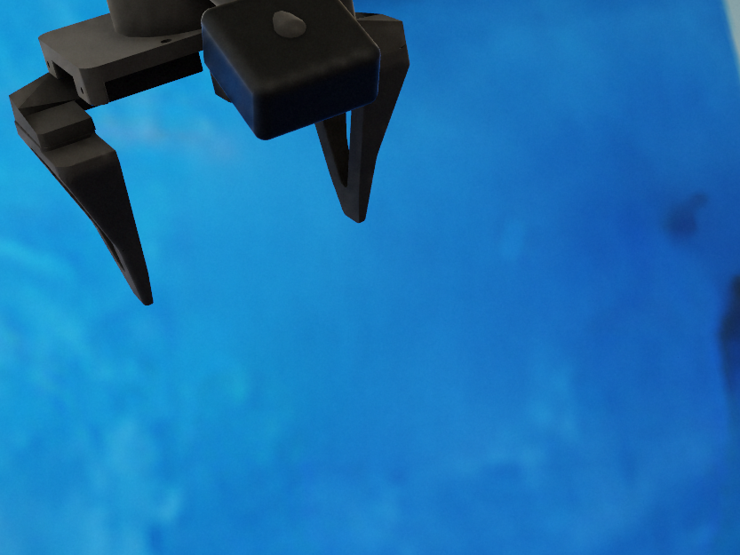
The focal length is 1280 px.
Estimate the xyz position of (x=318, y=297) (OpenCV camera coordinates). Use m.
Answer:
(-0.030, 0.011, 0.746)

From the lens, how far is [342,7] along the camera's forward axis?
1.270ft

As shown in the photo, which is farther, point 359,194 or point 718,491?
point 718,491

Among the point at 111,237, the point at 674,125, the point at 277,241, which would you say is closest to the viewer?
the point at 111,237

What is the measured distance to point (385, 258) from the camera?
0.76 meters

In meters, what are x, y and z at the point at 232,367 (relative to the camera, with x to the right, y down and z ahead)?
(-0.078, 0.051, 0.725)

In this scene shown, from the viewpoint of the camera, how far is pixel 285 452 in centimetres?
70.8

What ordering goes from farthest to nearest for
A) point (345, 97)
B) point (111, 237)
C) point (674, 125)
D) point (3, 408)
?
point (674, 125), point (3, 408), point (111, 237), point (345, 97)

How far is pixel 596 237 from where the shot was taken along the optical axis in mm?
777

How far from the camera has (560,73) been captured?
0.82 metres

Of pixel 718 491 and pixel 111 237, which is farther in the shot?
pixel 718 491

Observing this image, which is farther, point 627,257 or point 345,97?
point 627,257

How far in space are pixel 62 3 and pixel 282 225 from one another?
20.9cm

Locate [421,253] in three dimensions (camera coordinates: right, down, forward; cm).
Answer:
(3.1, -1.4, 76.3)

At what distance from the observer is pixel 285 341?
73.4 cm

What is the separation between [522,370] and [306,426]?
0.13 metres

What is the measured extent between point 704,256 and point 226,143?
29.8 cm

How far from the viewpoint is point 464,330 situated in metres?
0.74

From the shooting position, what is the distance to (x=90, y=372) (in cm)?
71.7

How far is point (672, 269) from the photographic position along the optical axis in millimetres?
773

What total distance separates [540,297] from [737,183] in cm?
15.2

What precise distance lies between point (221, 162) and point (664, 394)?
0.29 m

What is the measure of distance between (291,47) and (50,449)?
392mm
